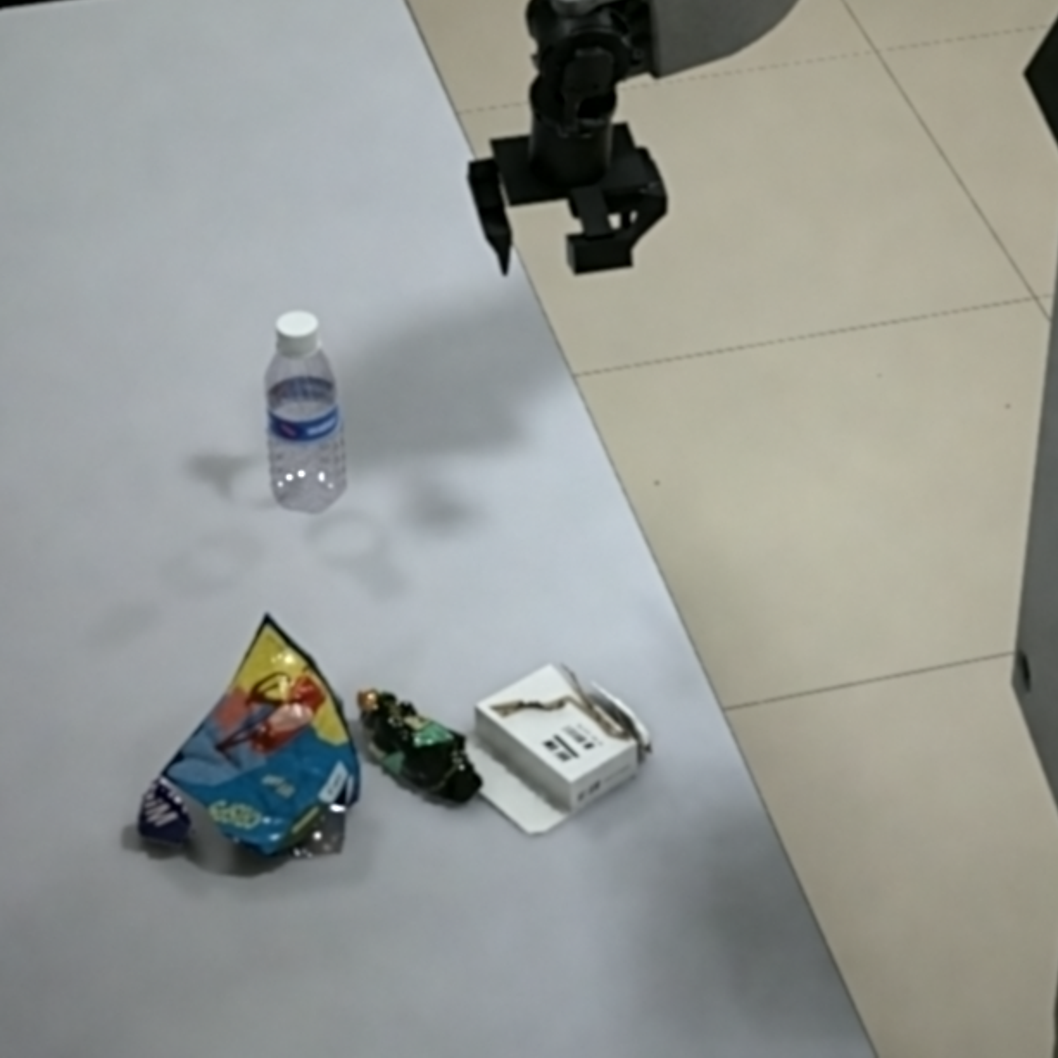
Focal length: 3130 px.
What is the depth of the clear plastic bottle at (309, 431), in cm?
234.8
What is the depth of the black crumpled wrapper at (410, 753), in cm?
216.7
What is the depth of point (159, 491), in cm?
241.2
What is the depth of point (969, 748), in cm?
327.9
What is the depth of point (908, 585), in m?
3.478
